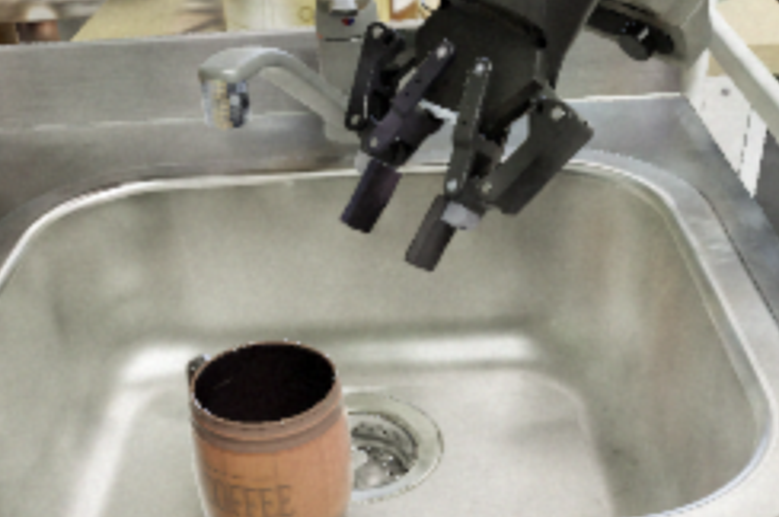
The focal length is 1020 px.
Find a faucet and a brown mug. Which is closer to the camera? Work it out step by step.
Faucet: at (228, 81), depth ≈ 47.4 cm
Brown mug: at (269, 451), depth ≈ 54.9 cm
Comparison: 47.4 < 54.9
Closer to the camera: faucet
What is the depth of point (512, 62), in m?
0.492
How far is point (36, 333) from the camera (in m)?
0.654
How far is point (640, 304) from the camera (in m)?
0.674
